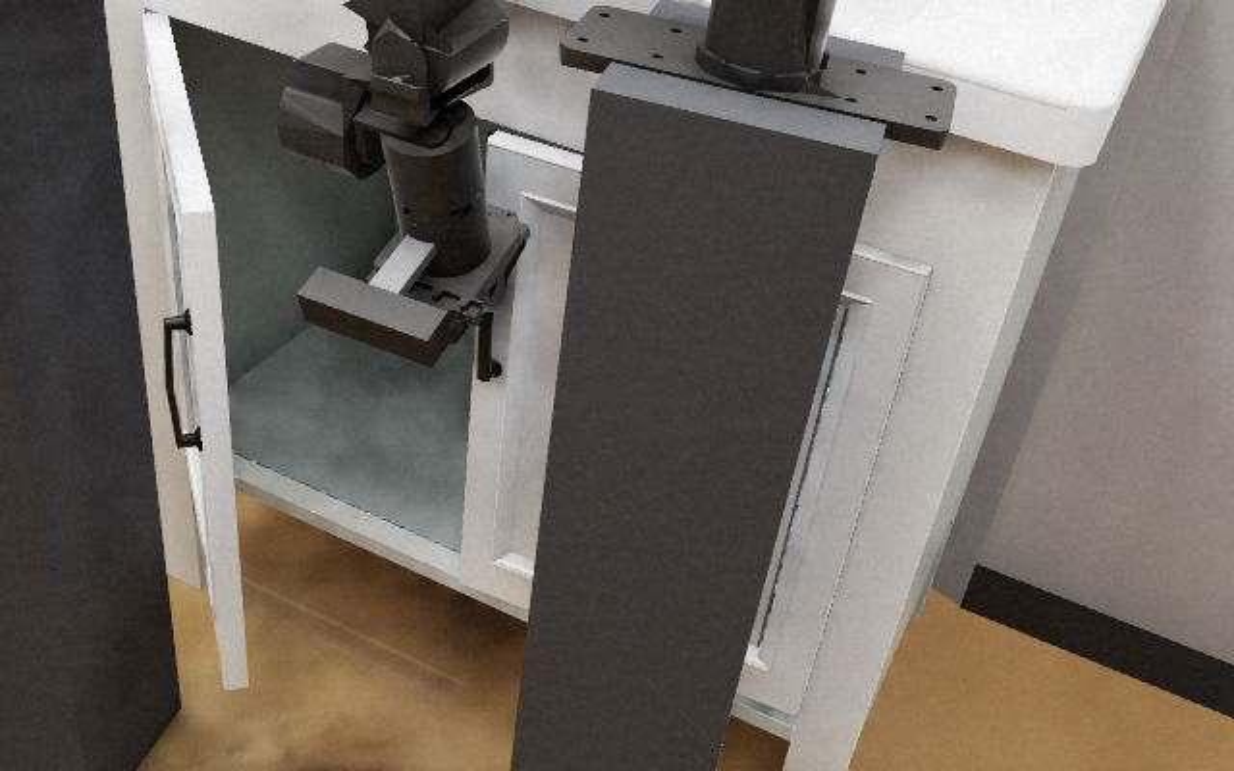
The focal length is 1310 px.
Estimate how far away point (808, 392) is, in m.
0.693
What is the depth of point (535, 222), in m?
0.924
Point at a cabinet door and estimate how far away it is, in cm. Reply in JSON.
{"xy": [199, 407], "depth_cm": 86.6}
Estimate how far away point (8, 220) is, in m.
0.806
